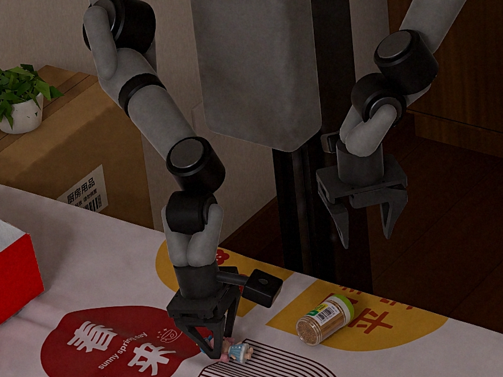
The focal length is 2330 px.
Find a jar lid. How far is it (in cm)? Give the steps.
Pixel: (350, 311)
Edge pixels: (333, 294), (350, 320)
Size in pixels = sqrt((350 - 333)**2 + (320 - 294)**2) = 31 px
Actual size ~ 4.1 cm
Depth = focal length * actual size / size in pixels = 2330 * 4.1 / 31 = 308.2 cm
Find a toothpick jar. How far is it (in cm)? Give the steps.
Pixel: (323, 317)
Edge pixels: (300, 337), (342, 308)
Size in pixels = sqrt((342 - 300)**2 + (337 - 308)**2) = 51 px
Actual size ~ 6.9 cm
Depth = focal length * actual size / size in pixels = 2330 * 6.9 / 51 = 315.2 cm
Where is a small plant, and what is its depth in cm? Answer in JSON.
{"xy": [16, 85], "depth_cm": 374.1}
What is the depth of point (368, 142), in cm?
285.5
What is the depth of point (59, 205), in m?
3.48
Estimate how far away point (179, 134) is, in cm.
304.4
